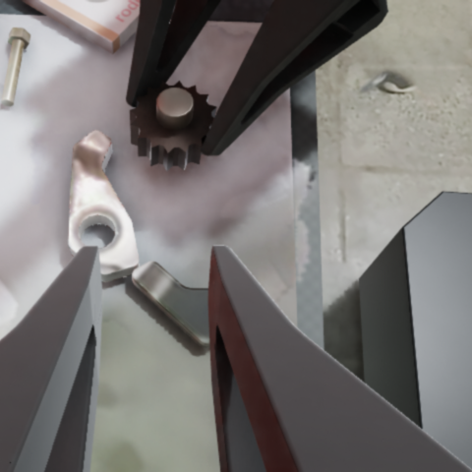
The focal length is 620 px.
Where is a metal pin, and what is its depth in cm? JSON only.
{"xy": [181, 109], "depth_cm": 21.0}
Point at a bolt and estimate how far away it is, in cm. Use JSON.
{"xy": [19, 33], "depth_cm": 27.0}
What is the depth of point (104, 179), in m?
0.239
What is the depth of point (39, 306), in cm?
8.7
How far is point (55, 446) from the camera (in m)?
0.098
